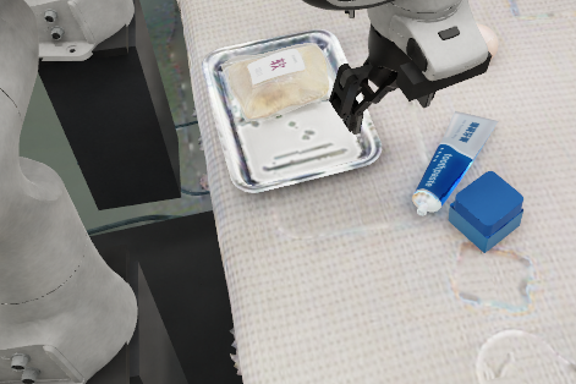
the blue box at (499, 209) width (cm)	8.0
